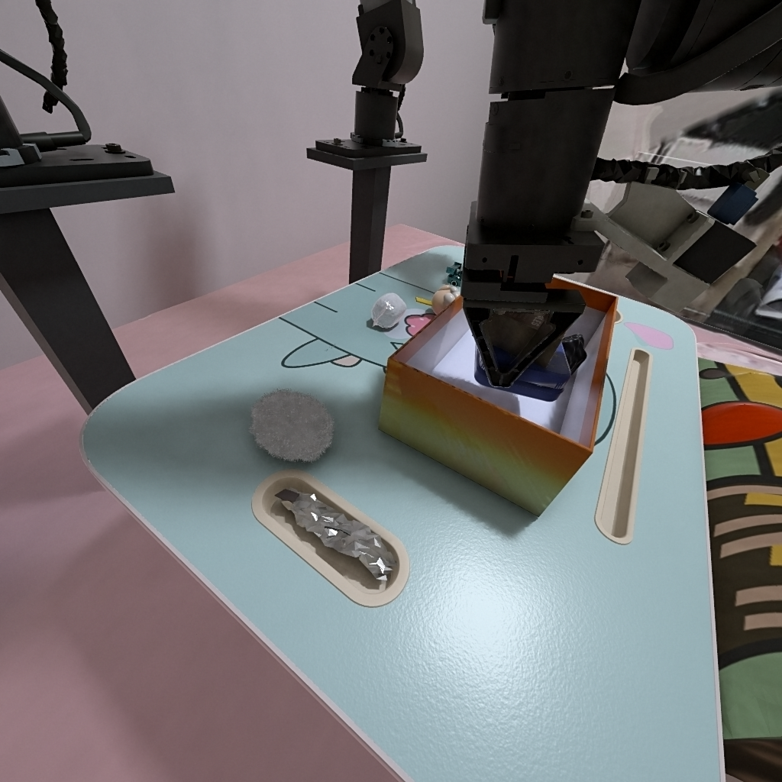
Width of the grey pom pom please. (in cm) No need to be exact. Number only. -> 5
camera to the grey pom pom distance pls
(in cm) No need to be exact. Number only. -> 20
